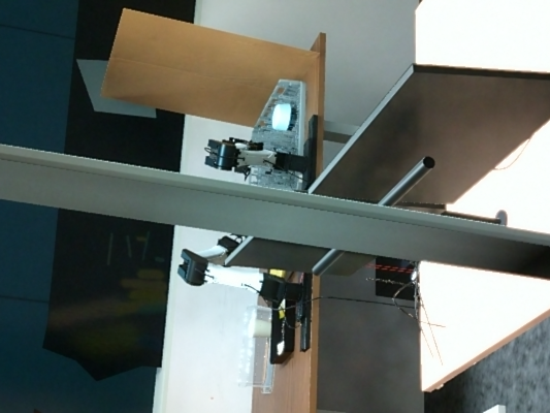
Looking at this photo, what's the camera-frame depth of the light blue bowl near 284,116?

4.20 meters

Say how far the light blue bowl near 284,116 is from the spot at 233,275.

0.81 meters

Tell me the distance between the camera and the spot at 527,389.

3.66 meters

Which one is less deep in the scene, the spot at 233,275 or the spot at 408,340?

the spot at 233,275

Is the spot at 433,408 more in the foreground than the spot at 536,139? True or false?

false

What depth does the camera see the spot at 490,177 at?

2.35 meters

